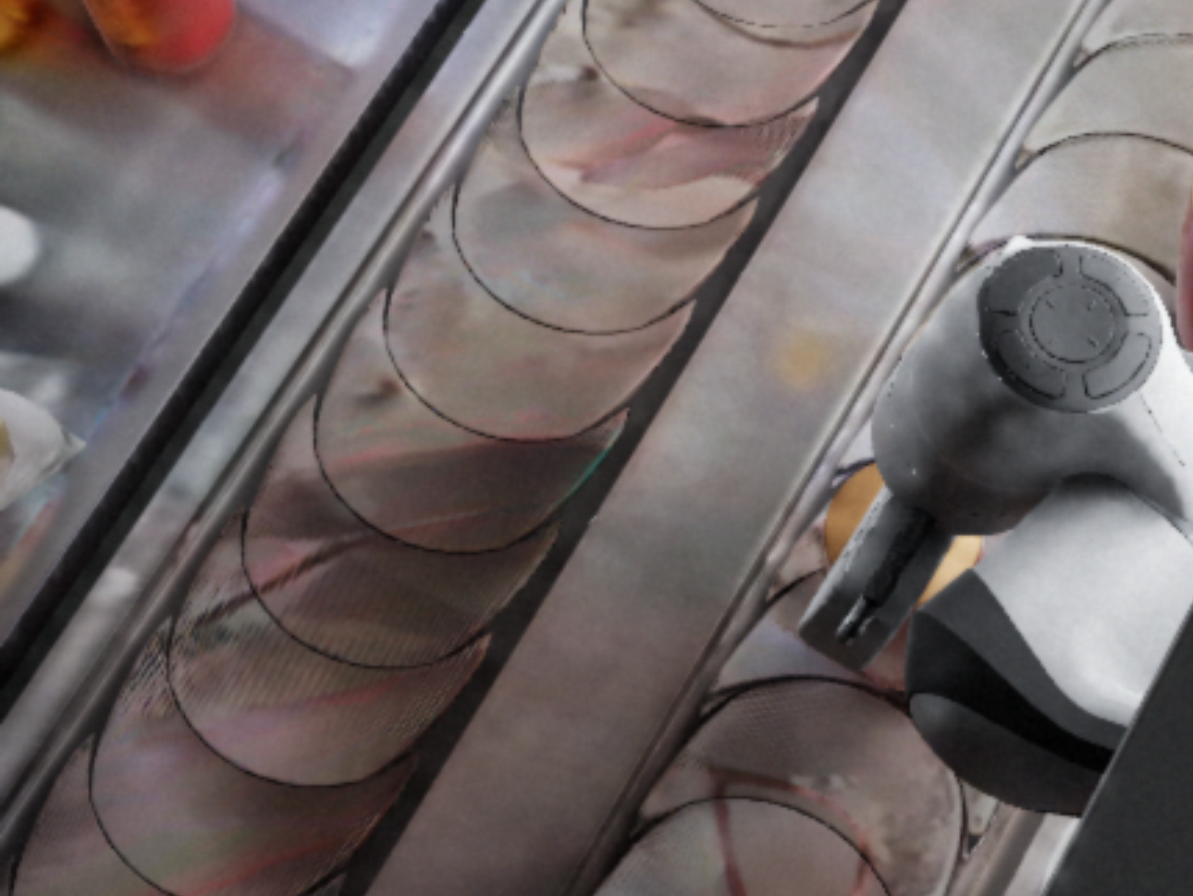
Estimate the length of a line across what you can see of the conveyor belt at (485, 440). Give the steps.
Real span ≈ 16.4 cm
Opposite edges: (341, 352), (573, 494)
Apparent span = √((573 − 341)² + (494 − 352)²) = 272 px
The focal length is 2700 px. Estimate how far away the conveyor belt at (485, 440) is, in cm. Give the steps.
Distance = focal length × real span ÷ apparent span = 2700 × 16.4 ÷ 272 = 162.8 cm
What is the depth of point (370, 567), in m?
1.515
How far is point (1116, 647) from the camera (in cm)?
100.7
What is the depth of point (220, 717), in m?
1.485
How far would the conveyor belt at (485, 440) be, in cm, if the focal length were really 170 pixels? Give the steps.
Distance = focal length × real span ÷ apparent span = 170 × 16.4 ÷ 272 = 10.2 cm
